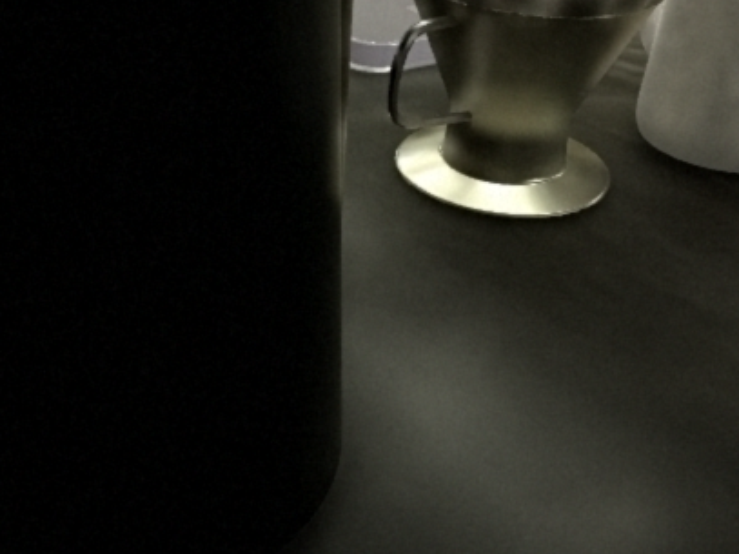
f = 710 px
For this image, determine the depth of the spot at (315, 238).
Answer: 4.6 inches
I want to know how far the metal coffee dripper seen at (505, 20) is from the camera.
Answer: 9.0 inches
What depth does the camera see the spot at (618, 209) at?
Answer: 11.0 inches
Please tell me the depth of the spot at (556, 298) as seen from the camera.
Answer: 9.0 inches
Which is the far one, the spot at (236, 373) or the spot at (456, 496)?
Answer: the spot at (456, 496)
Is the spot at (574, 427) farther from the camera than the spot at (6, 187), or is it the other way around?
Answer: the spot at (574, 427)
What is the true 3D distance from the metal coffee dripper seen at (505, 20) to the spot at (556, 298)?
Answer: 3.6 inches
